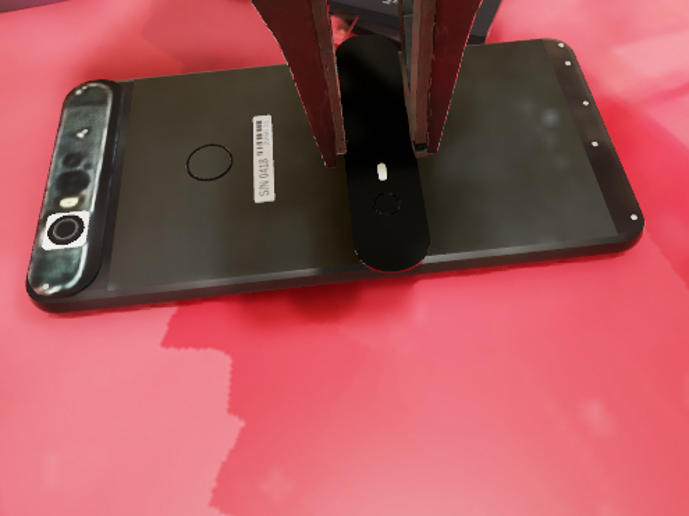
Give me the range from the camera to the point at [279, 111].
About 6.6 inches from the camera.
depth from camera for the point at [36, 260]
Roughly 5.8 inches.
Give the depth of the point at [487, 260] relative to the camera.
About 5.6 inches from the camera.
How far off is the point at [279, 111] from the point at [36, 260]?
About 2.9 inches apart.
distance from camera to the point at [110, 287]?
The depth is 5.6 inches.
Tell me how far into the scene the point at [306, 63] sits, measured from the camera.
4.5 inches.
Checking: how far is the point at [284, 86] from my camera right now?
It's roughly 6.8 inches from the lens.
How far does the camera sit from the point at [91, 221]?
Roughly 6.0 inches.
